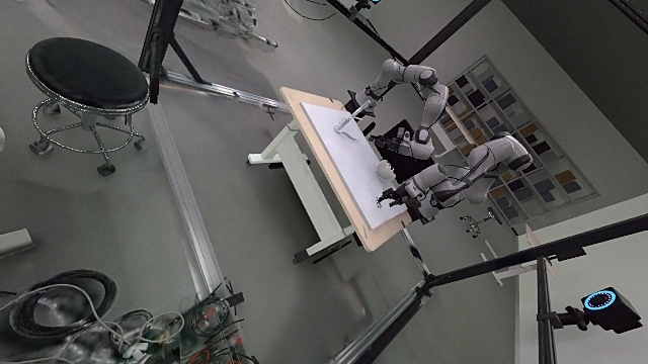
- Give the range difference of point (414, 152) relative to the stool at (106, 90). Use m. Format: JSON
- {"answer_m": 0.5}
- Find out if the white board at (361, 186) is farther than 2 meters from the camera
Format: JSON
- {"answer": false}
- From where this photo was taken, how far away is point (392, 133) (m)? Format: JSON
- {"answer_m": 2.0}
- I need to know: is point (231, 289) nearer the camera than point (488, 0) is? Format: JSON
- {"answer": true}
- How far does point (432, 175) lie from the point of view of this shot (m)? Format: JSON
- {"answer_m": 1.1}
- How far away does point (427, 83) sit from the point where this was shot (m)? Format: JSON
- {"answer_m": 1.5}
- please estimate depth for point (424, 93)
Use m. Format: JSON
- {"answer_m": 1.6}
